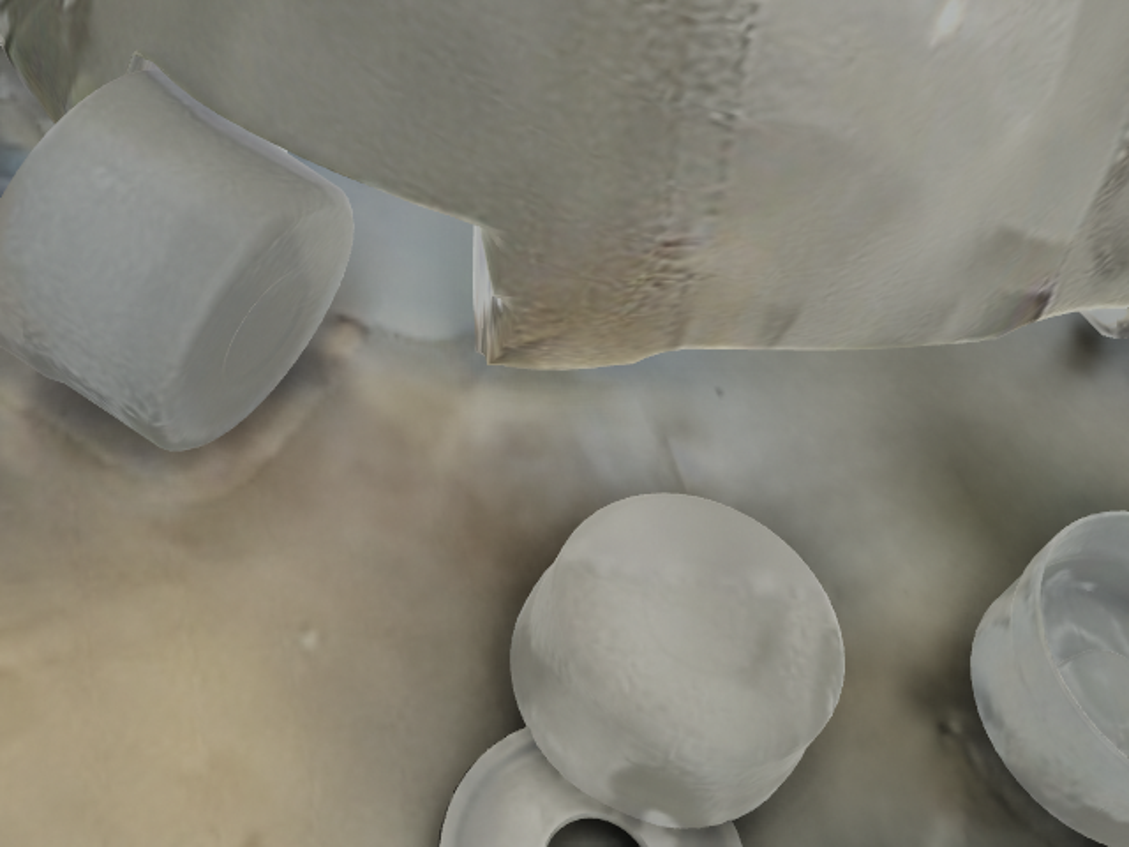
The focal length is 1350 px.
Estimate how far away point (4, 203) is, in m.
0.212
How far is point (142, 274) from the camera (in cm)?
21.0
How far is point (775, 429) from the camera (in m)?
0.294
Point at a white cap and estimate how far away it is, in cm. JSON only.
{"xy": [616, 646], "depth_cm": 22.0}
